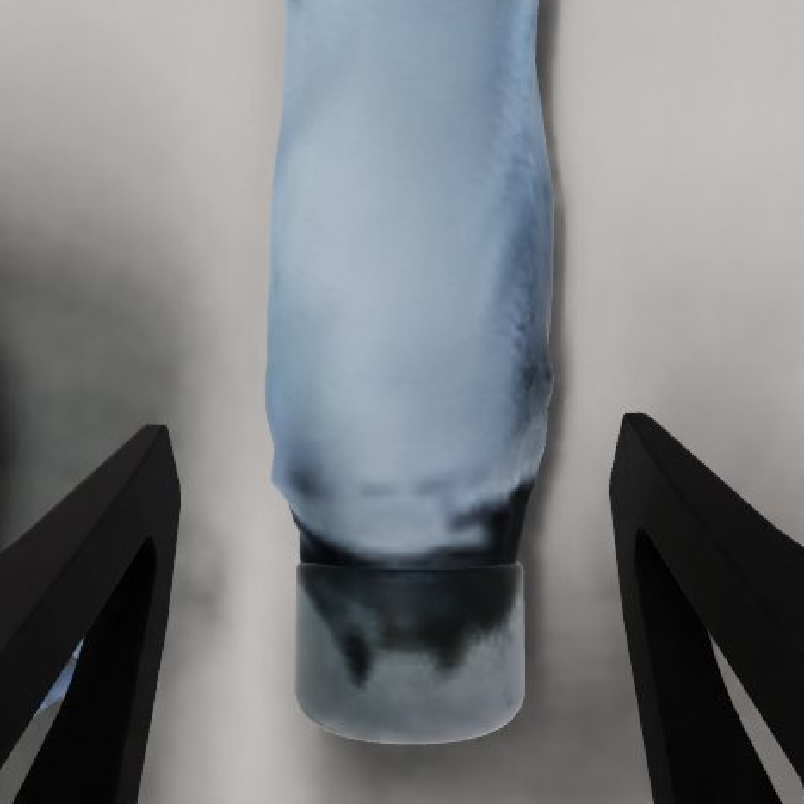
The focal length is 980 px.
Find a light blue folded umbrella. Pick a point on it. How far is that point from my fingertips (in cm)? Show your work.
Where the fingertips would meet: pixel (393, 454), depth: about 13.1 cm
Light blue folded umbrella: pixel (419, 73), depth: about 18.2 cm
Forward = object depth - fingertip depth = 18.2 - 13.1 = 5.1 cm
Right of the fingertips: about 0.5 cm
Down from the fingertips: about -6.7 cm
Total distance = sqrt(forward^2 + right^2 + down^2) = sqrt(5.1^2 + 0.5^2 + (-6.7)^2) = 8.4 cm
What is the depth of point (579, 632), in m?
0.220
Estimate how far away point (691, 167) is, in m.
0.227
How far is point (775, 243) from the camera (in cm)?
22.4
